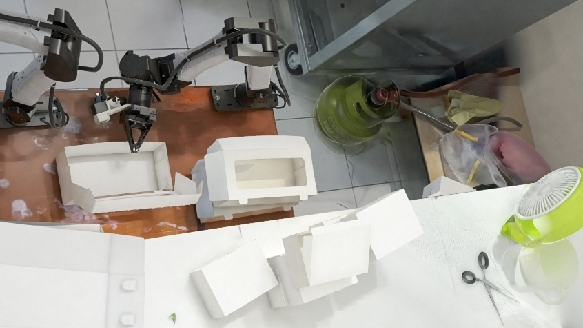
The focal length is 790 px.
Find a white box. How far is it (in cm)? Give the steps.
Pixel: (346, 247)
Opposite edges: (287, 262), (369, 243)
Span in pixels = √((369 − 287)² + (262 − 243)²) = 84 px
Physical span ≈ 18.7 cm
Distance from the camera = focal length × physical span ÷ span in pixels = 790 × 18.7 ÷ 84 = 175.9 cm
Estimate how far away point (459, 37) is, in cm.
285.8
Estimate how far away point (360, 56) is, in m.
2.873
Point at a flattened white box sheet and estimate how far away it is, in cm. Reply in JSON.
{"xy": [54, 296], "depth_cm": 155.6}
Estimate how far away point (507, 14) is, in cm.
269.4
